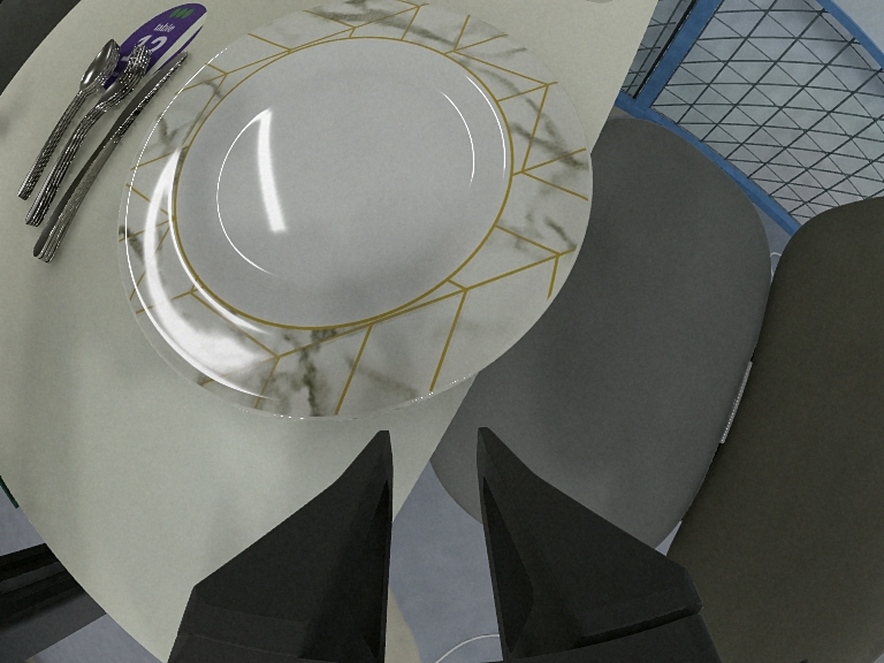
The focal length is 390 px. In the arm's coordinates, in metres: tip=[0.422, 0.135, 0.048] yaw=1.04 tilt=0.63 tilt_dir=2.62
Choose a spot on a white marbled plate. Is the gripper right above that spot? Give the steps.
White marbled plate: at (414, 245)
Going straight down, the gripper lands at: (434, 426)
Error right in the image ≈ -0.006 m
Error up in the image ≈ 0.081 m
Image right, in the arm's axes = (cos(yaw), sin(yaw)) = (cos(1.04), sin(1.04)) = (0.506, 0.862)
Image up, in the arm's axes = (-sin(yaw), cos(yaw)) = (-0.862, 0.506)
Move = error right · image right + error up · image up = -0.006 · (0.506, 0.862) + 0.081 · (-0.862, 0.506) = (-0.073, 0.036) m
Goal = tip + move = (0.422, 0.135) + (-0.073, 0.036) = (0.349, 0.171) m
Distance to move = √((-0.073)² + 0.036²) = 0.081 m
Lined up (within 0.02 m)? 0.081 ≥ 0.02, so no
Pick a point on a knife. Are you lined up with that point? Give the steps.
Knife: at (67, 199)
Going straight down, the gripper lands at: (434, 426)
Error right in the image ≈ -0.275 m
Error up in the image ≈ 0.153 m
Image right, in the arm's axes = (cos(yaw), sin(yaw)) = (cos(1.04), sin(1.04)) = (0.506, 0.862)
Image up, in the arm's axes = (-sin(yaw), cos(yaw)) = (-0.862, 0.506)
Move = error right · image right + error up · image up = -0.275 · (0.506, 0.862) + 0.153 · (-0.862, 0.506) = (-0.271, -0.160) m
Goal = tip + move = (0.422, 0.135) + (-0.271, -0.160) = (0.151, -0.025) m
Distance to move = √((-0.271)² + (-0.160)²) = 0.315 m
Lined up (within 0.02 m)? 0.315 ≥ 0.02, so no
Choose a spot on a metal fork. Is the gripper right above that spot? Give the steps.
Metal fork: at (109, 93)
Going straight down, the gripper lands at: (434, 426)
Error right in the image ≈ -0.272 m
Error up in the image ≈ 0.259 m
Image right, in the arm's axes = (cos(yaw), sin(yaw)) = (cos(1.04), sin(1.04)) = (0.506, 0.862)
Image up, in the arm's axes = (-sin(yaw), cos(yaw)) = (-0.862, 0.506)
Move = error right · image right + error up · image up = -0.272 · (0.506, 0.862) + 0.259 · (-0.862, 0.506) = (-0.361, -0.103) m
Goal = tip + move = (0.422, 0.135) + (-0.361, -0.103) = (0.061, 0.032) m
Distance to move = √((-0.361)² + (-0.103)²) = 0.375 m
Lined up (within 0.02 m)? 0.375 ≥ 0.02, so no
